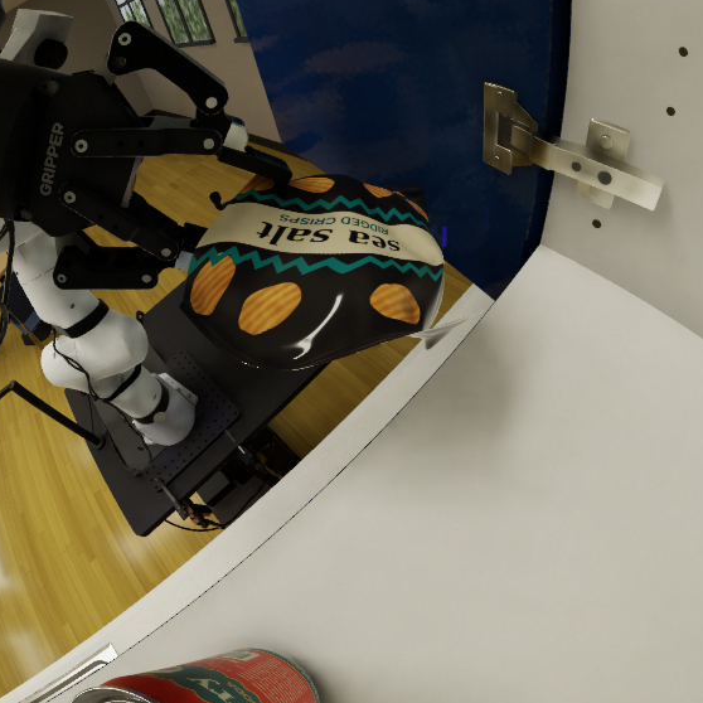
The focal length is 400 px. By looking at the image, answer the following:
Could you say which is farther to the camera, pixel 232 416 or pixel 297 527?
pixel 232 416

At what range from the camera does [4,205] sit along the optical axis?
0.373ft

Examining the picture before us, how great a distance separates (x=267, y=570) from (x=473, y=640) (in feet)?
0.335

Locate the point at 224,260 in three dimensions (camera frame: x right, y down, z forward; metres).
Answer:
(-0.053, -0.038, 0.157)

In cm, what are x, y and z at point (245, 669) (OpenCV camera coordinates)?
(-3.6, 11.9, 11.1)

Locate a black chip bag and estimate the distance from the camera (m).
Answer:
(277, 306), 0.153 m

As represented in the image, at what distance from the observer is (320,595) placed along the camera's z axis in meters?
0.163

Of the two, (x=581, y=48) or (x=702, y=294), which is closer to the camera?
(x=581, y=48)

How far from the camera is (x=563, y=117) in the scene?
0.559 ft

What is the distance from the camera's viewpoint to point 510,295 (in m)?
0.235

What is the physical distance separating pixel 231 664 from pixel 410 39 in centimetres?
34.8

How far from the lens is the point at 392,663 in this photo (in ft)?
0.463

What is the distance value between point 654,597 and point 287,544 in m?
0.186

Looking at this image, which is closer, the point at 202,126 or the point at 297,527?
the point at 202,126

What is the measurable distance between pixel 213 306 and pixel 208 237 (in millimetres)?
33

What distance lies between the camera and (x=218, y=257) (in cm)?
15.7

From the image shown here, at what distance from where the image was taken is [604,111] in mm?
150

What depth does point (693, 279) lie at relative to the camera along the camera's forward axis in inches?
6.79
